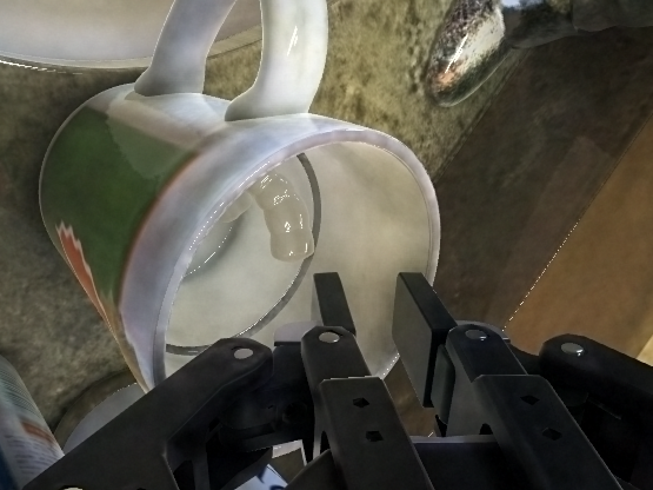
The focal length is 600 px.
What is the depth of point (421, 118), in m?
0.31
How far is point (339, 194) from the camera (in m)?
0.19
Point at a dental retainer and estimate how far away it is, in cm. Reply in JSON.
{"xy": [285, 240], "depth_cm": 20.3}
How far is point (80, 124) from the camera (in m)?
0.19
